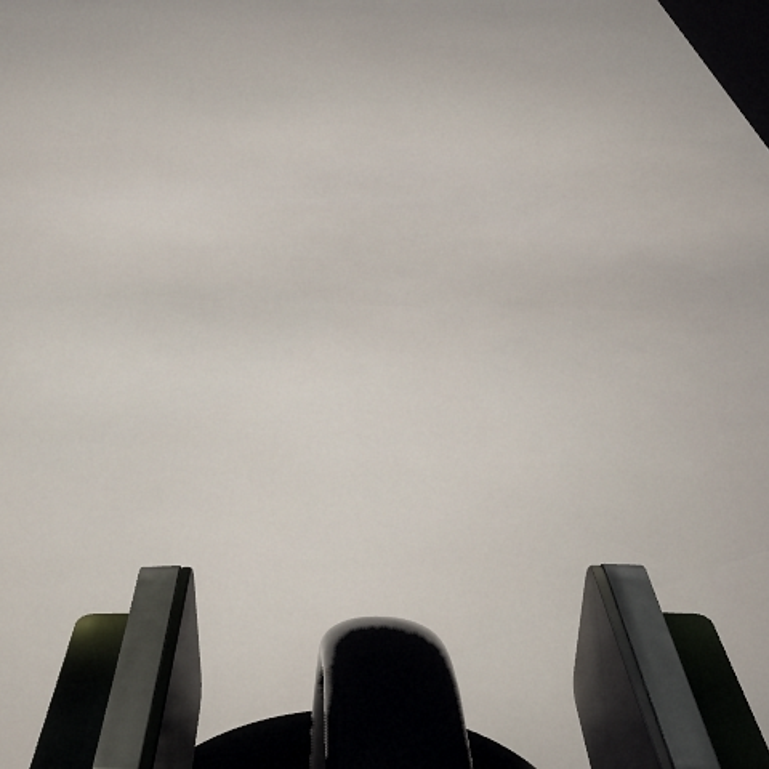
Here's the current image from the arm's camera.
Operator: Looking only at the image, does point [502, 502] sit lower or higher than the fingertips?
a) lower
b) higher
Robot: b
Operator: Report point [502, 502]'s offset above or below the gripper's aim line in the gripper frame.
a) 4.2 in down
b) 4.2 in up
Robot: a
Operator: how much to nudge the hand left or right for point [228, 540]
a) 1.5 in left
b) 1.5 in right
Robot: a
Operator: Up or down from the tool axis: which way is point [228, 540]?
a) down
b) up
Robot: a
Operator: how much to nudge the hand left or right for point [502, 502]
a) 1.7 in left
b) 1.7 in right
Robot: b
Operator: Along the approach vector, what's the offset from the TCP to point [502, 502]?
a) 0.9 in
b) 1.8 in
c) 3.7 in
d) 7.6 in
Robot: d
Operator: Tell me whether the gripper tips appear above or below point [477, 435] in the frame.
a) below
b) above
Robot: a
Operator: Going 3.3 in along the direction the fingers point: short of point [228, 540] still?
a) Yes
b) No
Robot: a
